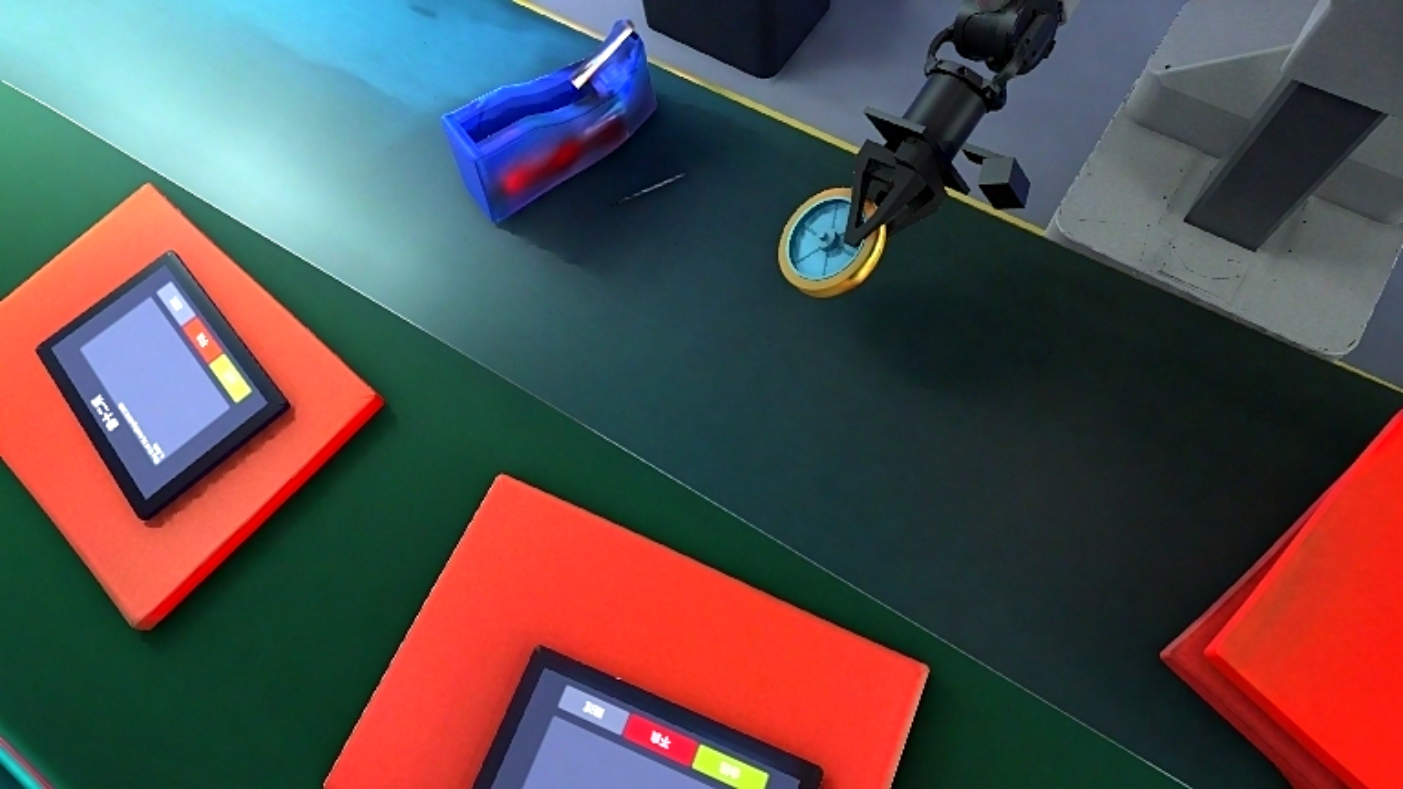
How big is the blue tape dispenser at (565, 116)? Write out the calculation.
Physical size ~ 22.0 cm
Edge pixels: (460, 174), (650, 71)
Apparent size = sqrt((650 - 460)**2 + (174 - 71)**2) = 216 px
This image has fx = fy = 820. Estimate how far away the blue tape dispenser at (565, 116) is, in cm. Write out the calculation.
Depth = focal length * physical size / apparent size = 820 * 22.0 / 216 = 83.5 cm
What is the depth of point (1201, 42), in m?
1.36
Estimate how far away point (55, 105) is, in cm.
99.9
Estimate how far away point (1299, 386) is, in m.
0.71
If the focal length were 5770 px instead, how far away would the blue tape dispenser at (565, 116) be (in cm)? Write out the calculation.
Depth = focal length * physical size / apparent size = 5770 * 22.0 / 216 = 587.7 cm
